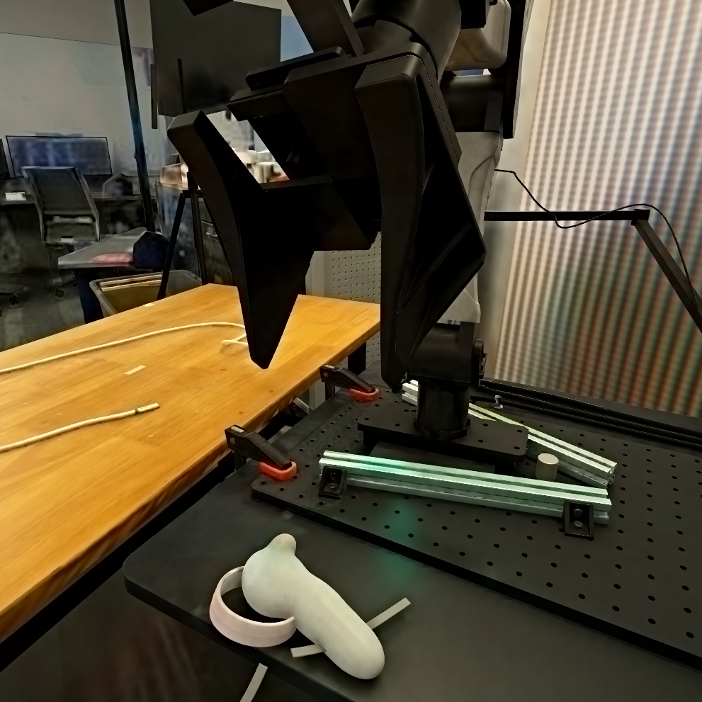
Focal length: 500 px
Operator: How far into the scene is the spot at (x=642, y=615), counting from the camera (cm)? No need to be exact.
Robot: around 40 centimetres
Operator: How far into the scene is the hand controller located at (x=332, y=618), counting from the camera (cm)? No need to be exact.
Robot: around 37 centimetres
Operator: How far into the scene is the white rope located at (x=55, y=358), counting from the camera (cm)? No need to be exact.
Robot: around 93 centimetres
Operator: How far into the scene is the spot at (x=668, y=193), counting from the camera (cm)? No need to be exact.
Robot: around 137 centimetres
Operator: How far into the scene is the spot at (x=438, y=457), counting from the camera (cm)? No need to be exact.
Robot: around 59 centimetres
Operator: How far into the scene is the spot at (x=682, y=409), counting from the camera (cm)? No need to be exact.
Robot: around 142 centimetres
